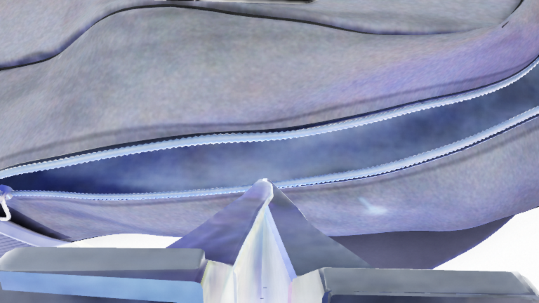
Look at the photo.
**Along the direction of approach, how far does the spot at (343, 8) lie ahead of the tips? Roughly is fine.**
0.05 meters

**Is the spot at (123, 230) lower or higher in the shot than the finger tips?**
lower

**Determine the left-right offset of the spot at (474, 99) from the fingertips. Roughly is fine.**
0.12 meters right

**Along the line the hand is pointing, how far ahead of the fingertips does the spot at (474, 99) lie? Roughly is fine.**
0.11 meters

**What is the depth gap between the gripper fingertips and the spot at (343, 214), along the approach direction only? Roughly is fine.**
0.03 meters

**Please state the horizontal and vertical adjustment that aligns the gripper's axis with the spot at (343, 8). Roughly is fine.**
0.03 meters right, 0.05 meters up

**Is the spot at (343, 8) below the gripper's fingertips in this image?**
no

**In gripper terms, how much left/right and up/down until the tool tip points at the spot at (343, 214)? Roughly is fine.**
0.03 meters right, 0.02 meters down

